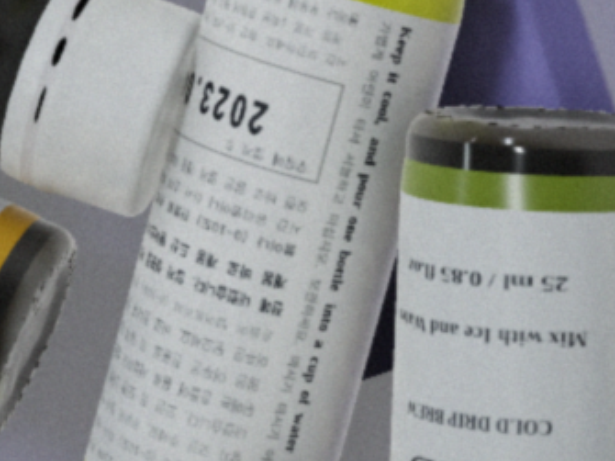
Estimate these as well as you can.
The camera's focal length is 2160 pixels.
Operator: Estimate depth: point (122,90). (Unit: inches)
Robot: approx. 7.8 inches
Operator: Give the 3D distance separating point (197,118) and point (412,329). (Unit: inches)
Robot: approx. 1.2 inches
Operator: How far off is point (489,190) from whoever took this picture in inches?
Robot: approx. 7.1 inches
Operator: Find the distance between point (177,153) and the camera. (Unit: inches)
Robot: approx. 8.0 inches
Operator: In this picture, how far from the camera is point (197,118) in inches?
Robot: approx. 7.9 inches
Operator: Give me the direct distance from point (177,153) to point (489,190). (Unit: inches)
Robot: approx. 1.4 inches
Operator: How far is point (434,270) from where the picture was taken in inches?
Robot: approx. 7.2 inches
Operator: What's the depth to point (412,329) in inches?
Robot: approx. 7.3 inches
